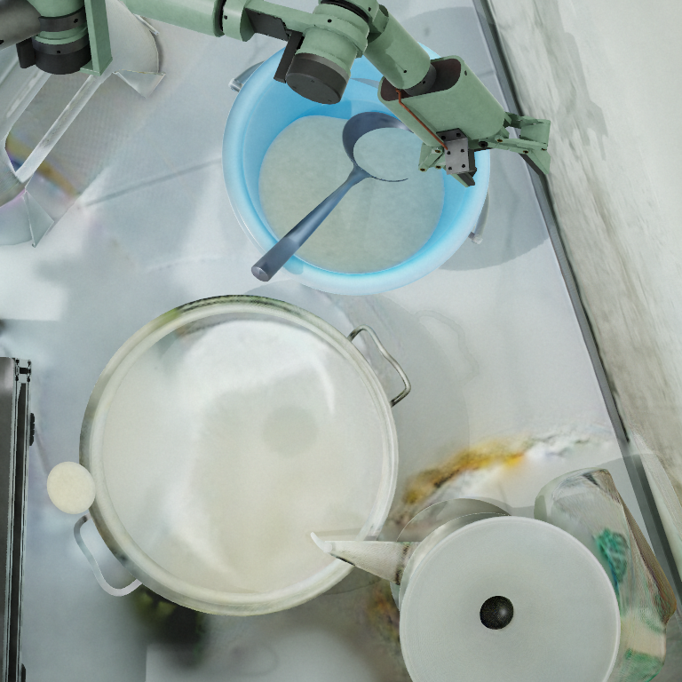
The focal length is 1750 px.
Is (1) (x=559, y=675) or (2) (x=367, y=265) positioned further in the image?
(2) (x=367, y=265)

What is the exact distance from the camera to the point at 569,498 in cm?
205.8

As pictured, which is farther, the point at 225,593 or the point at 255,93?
the point at 225,593

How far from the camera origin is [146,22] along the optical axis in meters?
2.459

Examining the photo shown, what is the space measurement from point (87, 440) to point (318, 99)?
2.566 ft

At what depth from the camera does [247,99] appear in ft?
7.199

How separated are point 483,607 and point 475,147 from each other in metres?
0.541

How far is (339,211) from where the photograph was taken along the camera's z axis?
2.385 meters

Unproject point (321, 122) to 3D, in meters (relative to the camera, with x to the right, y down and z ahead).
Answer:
(-0.027, -0.310, 2.488)

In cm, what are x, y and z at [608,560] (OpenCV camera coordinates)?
(31.1, 25.5, 203.3)

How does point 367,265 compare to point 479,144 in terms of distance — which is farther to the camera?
point 367,265

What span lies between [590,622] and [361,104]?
0.906 m

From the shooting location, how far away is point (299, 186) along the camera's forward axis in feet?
7.894

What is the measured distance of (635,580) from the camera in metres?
2.029

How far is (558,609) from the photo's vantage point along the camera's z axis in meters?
1.937

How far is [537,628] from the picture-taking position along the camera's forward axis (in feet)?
6.421

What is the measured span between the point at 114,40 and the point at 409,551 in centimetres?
75.2
